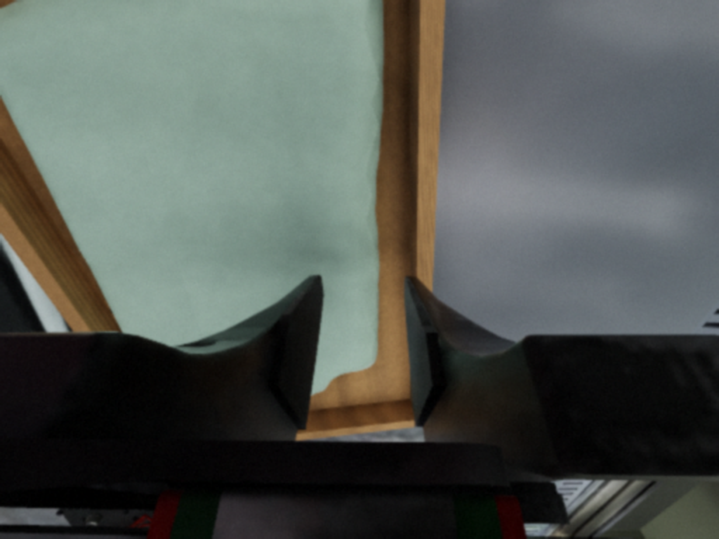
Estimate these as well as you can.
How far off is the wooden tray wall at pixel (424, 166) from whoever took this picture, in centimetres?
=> 13.6 centimetres.
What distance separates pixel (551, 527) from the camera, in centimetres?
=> Depth: 42.3 centimetres.
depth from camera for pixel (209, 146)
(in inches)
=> That's 5.2 inches.
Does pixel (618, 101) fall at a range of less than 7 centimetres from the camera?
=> no
